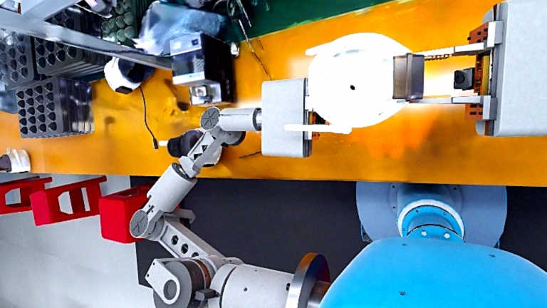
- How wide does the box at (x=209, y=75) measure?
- 180 mm.
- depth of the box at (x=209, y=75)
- 734 mm.
